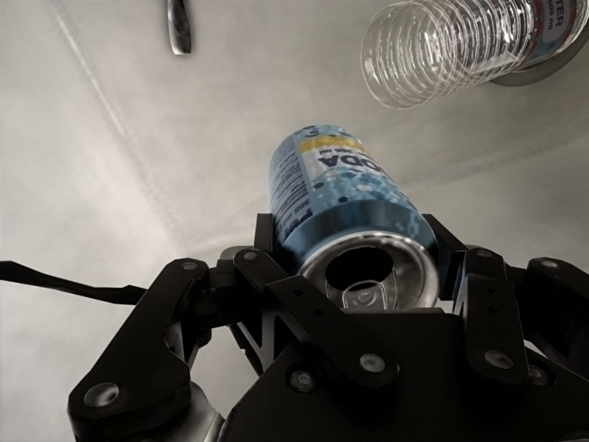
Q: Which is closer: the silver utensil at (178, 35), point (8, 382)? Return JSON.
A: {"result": "point (8, 382)"}
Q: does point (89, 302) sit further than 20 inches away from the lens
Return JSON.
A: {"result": false}
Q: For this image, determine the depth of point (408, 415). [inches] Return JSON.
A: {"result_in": 2.7}
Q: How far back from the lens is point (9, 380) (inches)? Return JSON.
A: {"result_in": 6.5}
